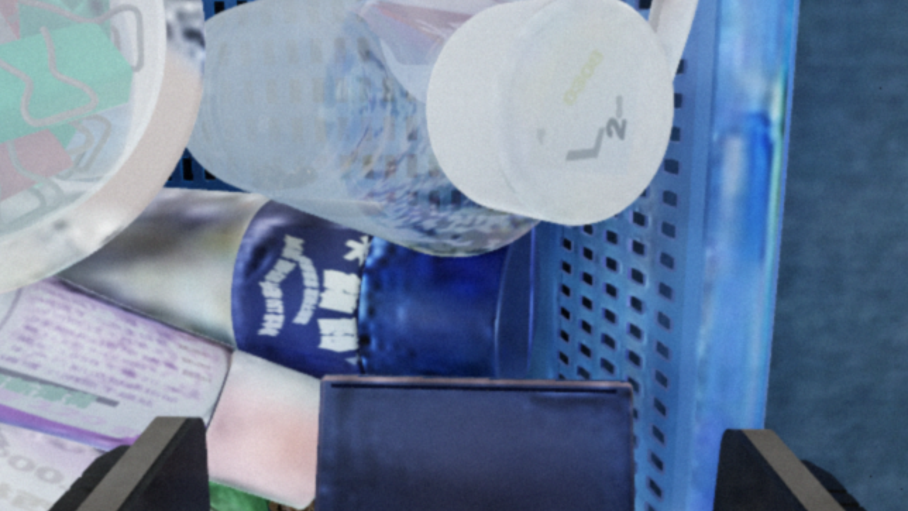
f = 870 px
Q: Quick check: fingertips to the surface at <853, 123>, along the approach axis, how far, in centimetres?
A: 15 centimetres
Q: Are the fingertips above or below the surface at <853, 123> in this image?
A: Below
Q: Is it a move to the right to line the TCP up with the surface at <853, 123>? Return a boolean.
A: True
